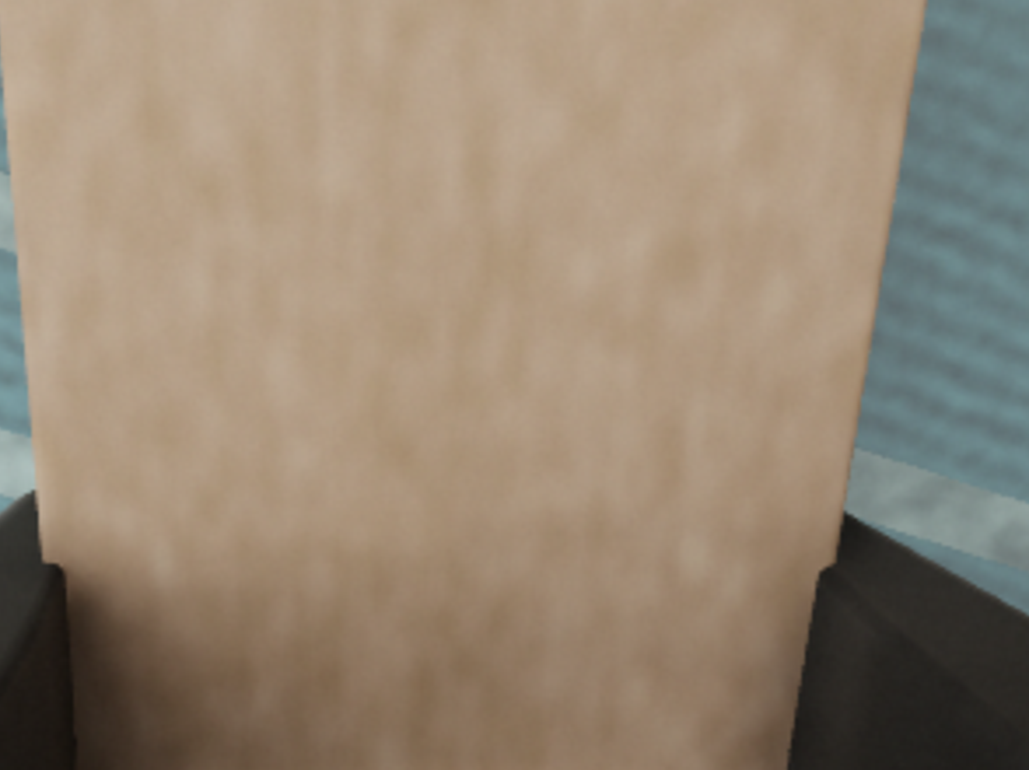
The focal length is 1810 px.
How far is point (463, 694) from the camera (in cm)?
6.4
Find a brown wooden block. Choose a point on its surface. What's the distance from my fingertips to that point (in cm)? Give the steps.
Where the fingertips would meet: at (411, 616), depth ≈ 7.6 cm
Brown wooden block: at (502, 526), depth ≈ 6.1 cm
Ahead = object depth - fingertip depth = 6.1 - 7.6 = -1.5 cm
Right of the fingertips ≈ 0.2 cm
Down from the fingertips ≈ -0.7 cm
Straight-line distance = √(ahead² + right² + down²) = √((-1.5)² + 0.2² + (-0.7)²) = 1.7 cm
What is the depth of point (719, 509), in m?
0.060
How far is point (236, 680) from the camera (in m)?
0.064
